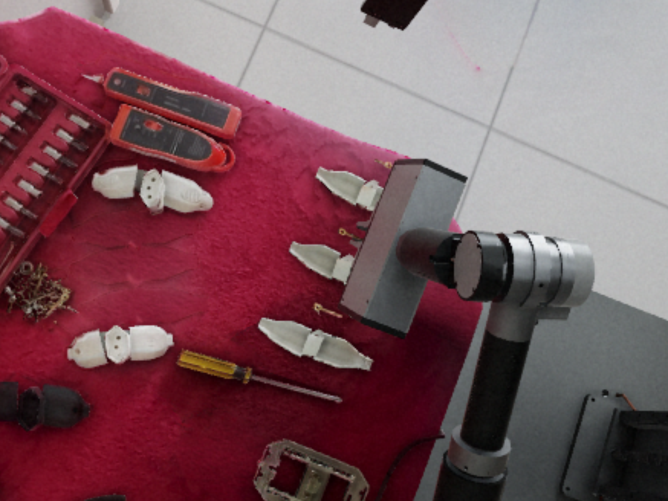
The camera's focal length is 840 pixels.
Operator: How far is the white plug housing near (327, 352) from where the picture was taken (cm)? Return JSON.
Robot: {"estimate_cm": 90.2}
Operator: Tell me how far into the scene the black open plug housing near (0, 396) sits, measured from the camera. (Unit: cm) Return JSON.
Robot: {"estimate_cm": 83.9}
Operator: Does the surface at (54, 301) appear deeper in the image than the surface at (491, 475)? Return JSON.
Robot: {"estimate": true}
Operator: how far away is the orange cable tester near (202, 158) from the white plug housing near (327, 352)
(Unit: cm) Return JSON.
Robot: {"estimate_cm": 24.7}
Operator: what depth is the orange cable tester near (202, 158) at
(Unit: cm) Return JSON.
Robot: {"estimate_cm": 89.5}
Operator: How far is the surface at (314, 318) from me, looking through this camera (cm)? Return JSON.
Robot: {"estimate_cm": 91.0}
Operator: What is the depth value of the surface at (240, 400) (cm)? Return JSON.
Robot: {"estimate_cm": 88.4}
